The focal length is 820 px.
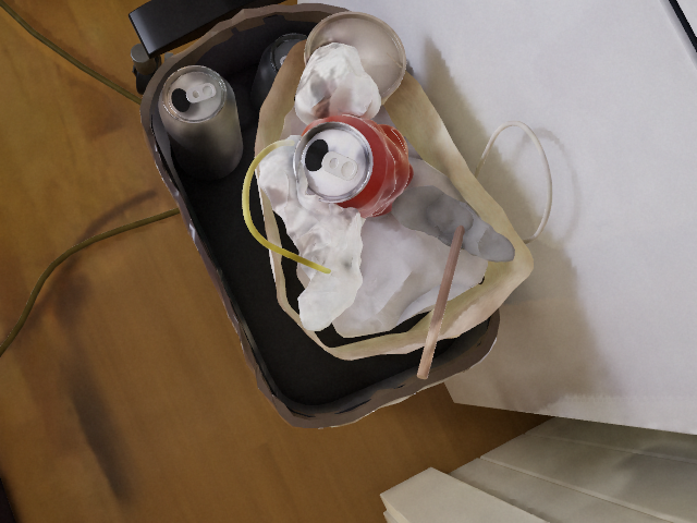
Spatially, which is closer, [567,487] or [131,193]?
[567,487]

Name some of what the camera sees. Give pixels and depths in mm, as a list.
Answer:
- used tissue ball [327,75]: 586 mm
- red drink can [351,145]: 543 mm
- crumpled tissue [328,290]: 510 mm
- grey scrap [435,215]: 572 mm
- thin pinkish-brown stick [444,296]: 550 mm

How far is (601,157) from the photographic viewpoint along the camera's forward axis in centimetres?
49.5

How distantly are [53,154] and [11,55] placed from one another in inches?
6.78

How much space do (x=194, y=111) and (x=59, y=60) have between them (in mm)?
683

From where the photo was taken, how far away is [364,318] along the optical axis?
613mm

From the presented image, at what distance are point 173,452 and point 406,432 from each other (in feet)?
1.127

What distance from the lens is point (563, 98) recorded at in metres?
0.507

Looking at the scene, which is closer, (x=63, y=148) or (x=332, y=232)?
(x=332, y=232)

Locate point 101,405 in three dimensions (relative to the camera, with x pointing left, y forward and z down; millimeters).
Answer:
(359, 1185, 210)

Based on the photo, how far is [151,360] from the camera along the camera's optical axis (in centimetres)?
120.2

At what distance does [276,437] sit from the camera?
1200mm

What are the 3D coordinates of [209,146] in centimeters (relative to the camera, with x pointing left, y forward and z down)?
(12.2, 71.4, -10.1)

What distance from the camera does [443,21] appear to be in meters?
0.629

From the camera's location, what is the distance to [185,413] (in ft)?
3.917

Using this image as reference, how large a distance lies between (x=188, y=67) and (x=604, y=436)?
2.122 ft

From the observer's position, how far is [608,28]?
0.430 meters

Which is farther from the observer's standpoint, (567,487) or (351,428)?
(351,428)
